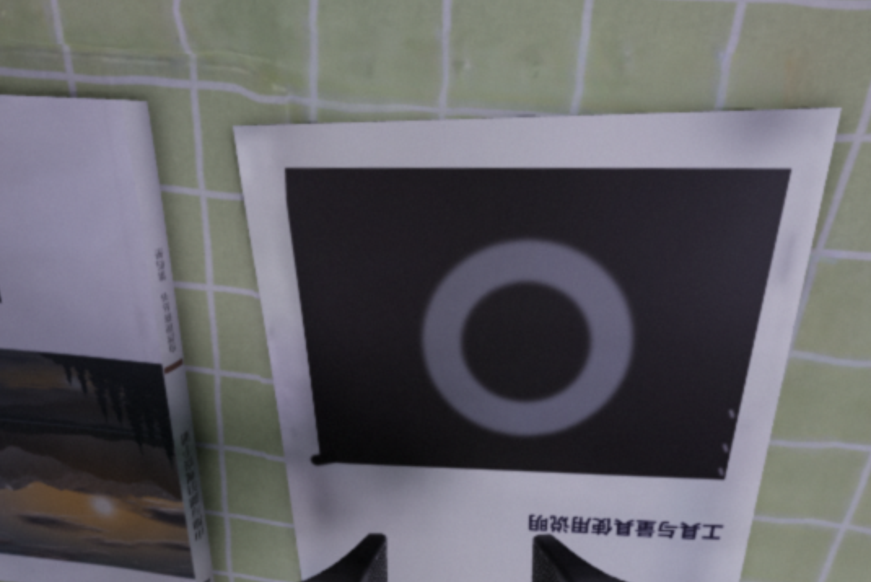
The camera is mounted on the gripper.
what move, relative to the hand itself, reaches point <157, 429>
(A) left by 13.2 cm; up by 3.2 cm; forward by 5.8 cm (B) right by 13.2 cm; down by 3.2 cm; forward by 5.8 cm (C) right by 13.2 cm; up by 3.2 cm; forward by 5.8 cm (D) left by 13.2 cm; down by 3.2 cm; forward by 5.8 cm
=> A
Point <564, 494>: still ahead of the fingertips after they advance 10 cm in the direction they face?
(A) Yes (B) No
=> B
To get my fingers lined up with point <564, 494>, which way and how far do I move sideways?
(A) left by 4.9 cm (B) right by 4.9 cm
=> B
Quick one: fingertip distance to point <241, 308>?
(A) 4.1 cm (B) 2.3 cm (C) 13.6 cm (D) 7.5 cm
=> C
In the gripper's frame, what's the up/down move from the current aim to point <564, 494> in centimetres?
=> up by 0.3 cm
